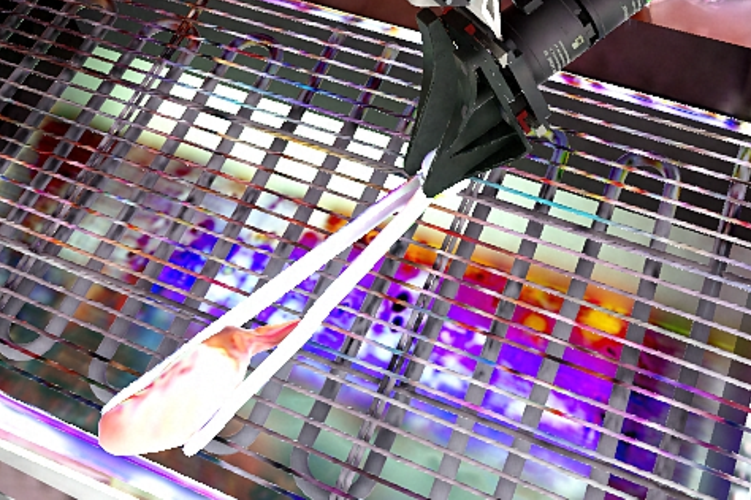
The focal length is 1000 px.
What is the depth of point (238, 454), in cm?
83.9
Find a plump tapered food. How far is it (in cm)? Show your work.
Position in the image: (167, 420)
Opposite edges: (112, 454), (279, 322)
Size in the image = √((279 − 112)² + (454 − 322)²) = 213 px
Real size ≈ 13.7 cm
Depth = focal length × real size / size in the image = 1000 × 13.7 / 213 = 64.3 cm
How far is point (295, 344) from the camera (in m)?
0.68
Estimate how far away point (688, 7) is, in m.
1.02
